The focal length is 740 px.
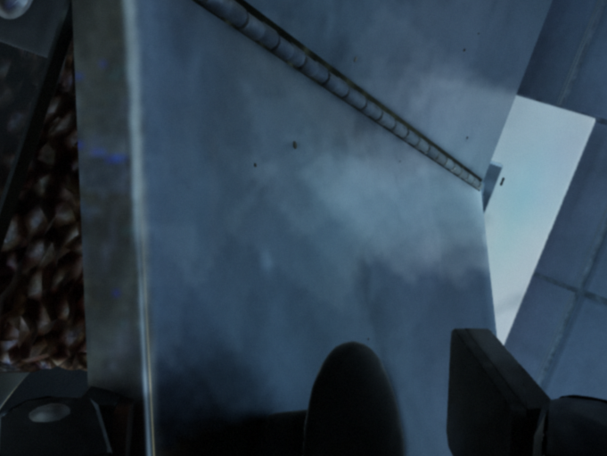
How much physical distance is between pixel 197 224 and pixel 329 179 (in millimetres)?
58

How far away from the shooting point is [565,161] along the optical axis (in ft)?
1.436

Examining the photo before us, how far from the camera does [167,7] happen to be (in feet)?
0.359

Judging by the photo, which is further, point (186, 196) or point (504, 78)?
point (504, 78)

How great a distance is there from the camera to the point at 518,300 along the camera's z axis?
0.445 metres

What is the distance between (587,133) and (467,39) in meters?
0.216

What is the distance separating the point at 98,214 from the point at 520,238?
38.1 centimetres

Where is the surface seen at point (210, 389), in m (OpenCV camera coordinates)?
(-0.014, 0.024, 0.108)

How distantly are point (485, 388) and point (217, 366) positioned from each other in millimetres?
39

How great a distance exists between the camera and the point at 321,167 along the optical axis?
159mm

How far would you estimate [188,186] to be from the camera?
0.357 ft

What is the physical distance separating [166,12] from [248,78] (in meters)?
0.025

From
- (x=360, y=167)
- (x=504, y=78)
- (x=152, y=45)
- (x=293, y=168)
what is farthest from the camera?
(x=504, y=78)

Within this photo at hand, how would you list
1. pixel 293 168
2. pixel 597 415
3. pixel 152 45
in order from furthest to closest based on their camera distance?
pixel 293 168 > pixel 152 45 > pixel 597 415

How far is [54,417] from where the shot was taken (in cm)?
8.2

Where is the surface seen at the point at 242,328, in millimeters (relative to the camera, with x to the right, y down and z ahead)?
(-10, 16, 119)

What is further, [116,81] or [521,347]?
[521,347]

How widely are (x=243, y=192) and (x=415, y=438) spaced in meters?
0.105

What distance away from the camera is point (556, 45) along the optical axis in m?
0.448

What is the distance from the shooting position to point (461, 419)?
12.1cm

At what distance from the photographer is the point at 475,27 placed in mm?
251

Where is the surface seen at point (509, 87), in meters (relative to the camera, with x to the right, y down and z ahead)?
(0.089, -0.061, 0.322)
